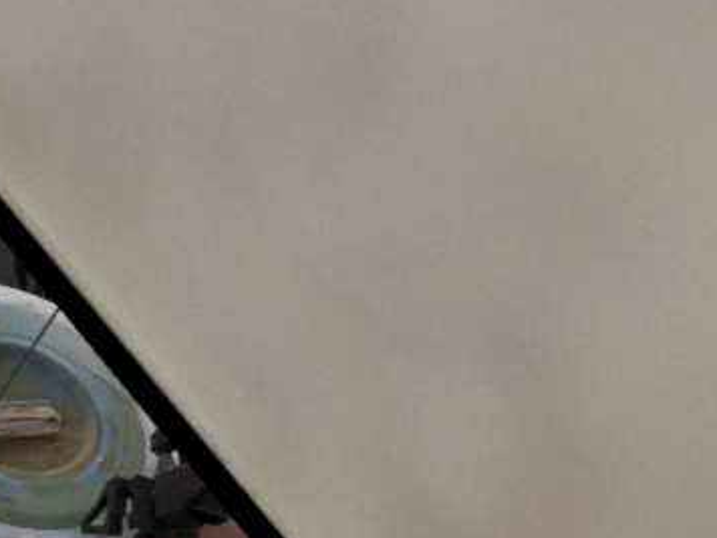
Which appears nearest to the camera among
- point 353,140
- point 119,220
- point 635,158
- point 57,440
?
point 635,158

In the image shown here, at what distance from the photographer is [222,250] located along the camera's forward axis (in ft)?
3.417

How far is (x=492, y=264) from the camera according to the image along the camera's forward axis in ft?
3.006

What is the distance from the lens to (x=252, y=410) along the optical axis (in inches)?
41.75

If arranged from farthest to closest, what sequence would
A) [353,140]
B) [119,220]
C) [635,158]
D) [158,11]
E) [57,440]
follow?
[57,440] → [119,220] → [158,11] → [353,140] → [635,158]

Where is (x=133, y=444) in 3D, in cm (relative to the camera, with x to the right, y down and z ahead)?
(-30.1, 23.5, 177.8)

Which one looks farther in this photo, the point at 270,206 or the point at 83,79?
the point at 83,79

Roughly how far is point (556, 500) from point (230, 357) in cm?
29.1

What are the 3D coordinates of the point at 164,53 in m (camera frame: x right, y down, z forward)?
(-0.151, -0.167, 1.030)

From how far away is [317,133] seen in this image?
97.0 cm

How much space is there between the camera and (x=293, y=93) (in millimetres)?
974

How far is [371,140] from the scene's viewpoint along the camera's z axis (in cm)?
94.7

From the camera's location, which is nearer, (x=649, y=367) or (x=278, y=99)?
(x=649, y=367)

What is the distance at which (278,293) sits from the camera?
40.19 inches

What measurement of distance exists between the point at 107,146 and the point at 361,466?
0.332 m

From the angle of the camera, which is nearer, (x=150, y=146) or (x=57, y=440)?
(x=150, y=146)

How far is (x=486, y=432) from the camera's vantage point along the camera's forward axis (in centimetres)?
94.8

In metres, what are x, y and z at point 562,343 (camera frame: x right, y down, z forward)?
(0.140, 0.051, 0.900)

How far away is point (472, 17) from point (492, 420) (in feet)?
0.932

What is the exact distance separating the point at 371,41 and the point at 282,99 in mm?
90

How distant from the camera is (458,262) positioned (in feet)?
3.053

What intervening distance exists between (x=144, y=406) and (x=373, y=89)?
35.7 cm

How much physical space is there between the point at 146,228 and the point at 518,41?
36.7cm
